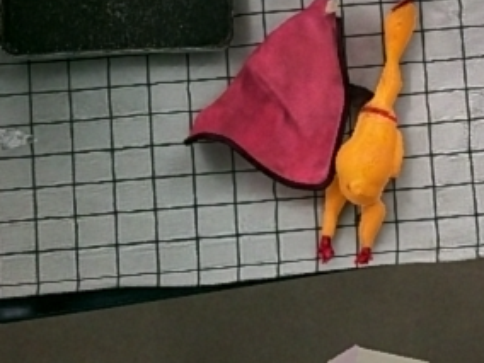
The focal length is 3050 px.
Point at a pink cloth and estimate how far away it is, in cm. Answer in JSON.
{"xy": [304, 116], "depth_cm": 365.9}
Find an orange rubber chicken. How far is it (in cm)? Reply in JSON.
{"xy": [367, 161], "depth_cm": 361.0}
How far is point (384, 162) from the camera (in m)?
3.622
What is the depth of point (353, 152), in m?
3.615
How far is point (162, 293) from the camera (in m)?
3.644
